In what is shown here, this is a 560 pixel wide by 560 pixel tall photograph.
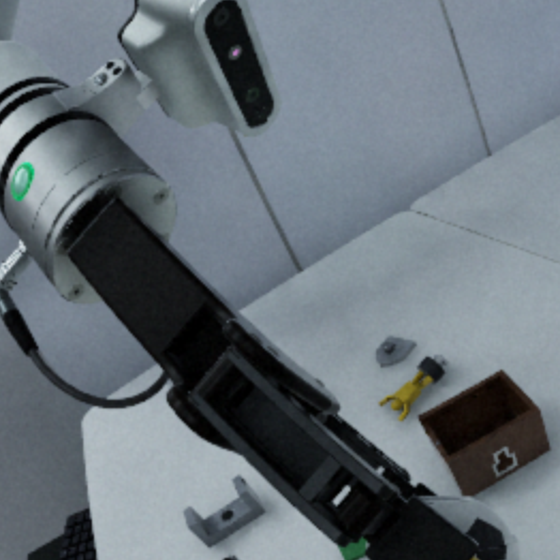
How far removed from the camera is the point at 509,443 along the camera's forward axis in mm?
365

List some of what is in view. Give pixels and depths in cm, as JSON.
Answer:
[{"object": "grey u-shaped block", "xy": [249, 509], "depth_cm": 46.7}, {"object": "brown box", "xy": [503, 417], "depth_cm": 42.3}]

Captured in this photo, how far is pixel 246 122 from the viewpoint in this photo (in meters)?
0.257

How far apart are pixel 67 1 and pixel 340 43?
404mm

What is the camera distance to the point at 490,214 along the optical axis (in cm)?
73.1

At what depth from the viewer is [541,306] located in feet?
1.713

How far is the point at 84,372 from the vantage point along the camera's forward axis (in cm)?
80.8

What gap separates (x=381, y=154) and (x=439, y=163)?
0.376ft

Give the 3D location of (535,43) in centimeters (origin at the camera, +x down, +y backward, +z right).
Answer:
(-44.4, -88.2, 45.0)

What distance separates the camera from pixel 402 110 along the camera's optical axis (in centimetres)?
84.6

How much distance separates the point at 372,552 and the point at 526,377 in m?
0.395

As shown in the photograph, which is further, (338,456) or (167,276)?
(167,276)

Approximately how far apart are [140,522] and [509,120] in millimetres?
869

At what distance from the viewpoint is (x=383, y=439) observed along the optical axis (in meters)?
0.480

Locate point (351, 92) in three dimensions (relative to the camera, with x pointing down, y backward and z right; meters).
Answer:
(-0.284, -0.810, 0.100)

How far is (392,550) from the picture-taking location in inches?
4.46
